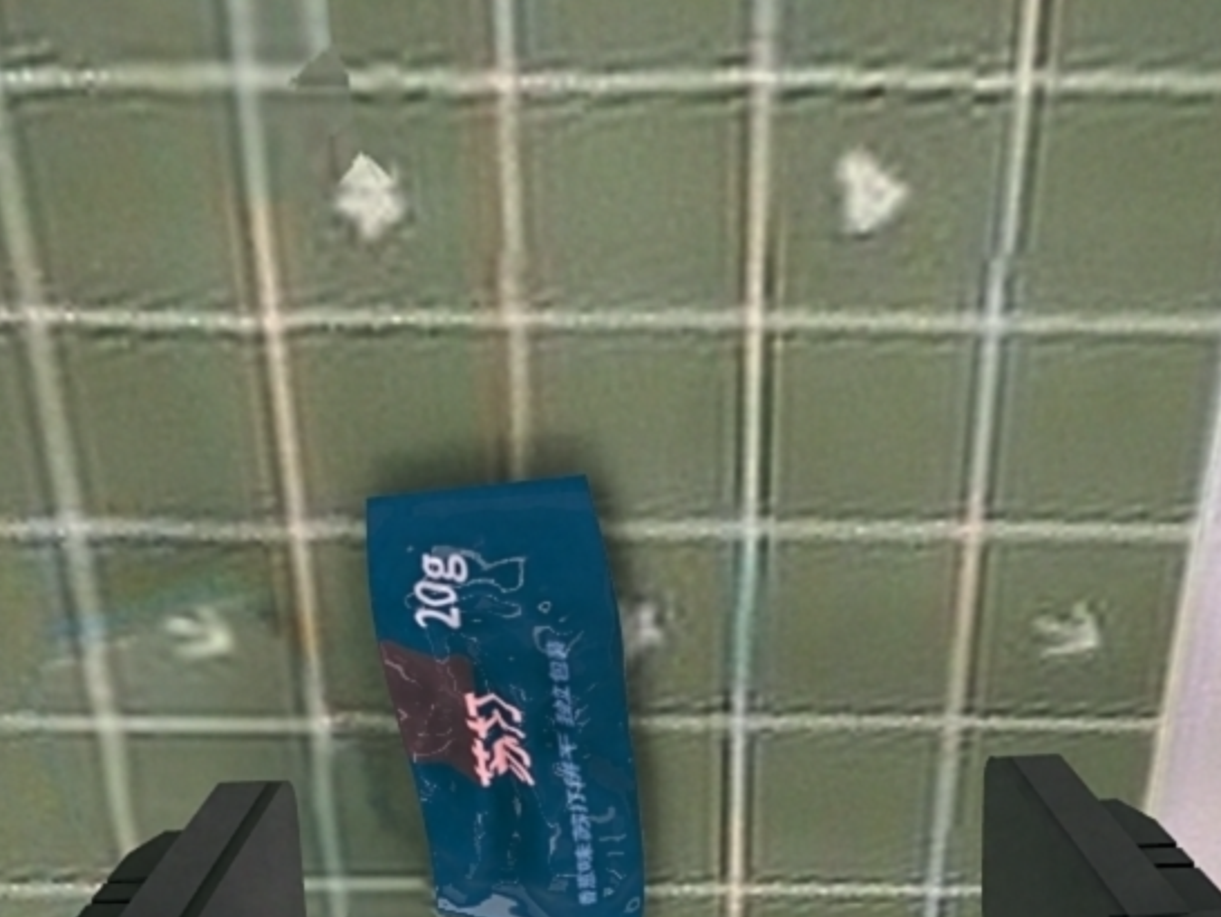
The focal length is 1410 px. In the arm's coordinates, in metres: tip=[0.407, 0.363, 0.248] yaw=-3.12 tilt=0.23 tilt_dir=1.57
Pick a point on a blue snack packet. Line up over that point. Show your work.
Blue snack packet: pixel (517, 801)
Spot straight below the gripper: (630, 360)
Error right in the picture ≈ -0.029 m
Error up in the picture ≈ -0.104 m
Picture right, in the arm's axes = (cos(yaw), sin(yaw)) = (cos(-3.12), sin(-3.12)) = (-1.000, -0.022)
Picture up, in the arm's axes = (-sin(yaw), cos(yaw)) = (0.022, -1.000)
Move = error right × picture right + error up × picture up = -0.029 × (-1.000, -0.022) + (-0.104) × (0.022, -1.000) = (0.027, 0.105) m
Goal = tip + move = (0.407, 0.363) + (0.027, 0.105) = (0.434, 0.468) m
Length of the move = √(0.027² + 0.105²) = 0.108 m
Lined up to begin with (within 0.02 m)? 0.108 ≥ 0.02, so no
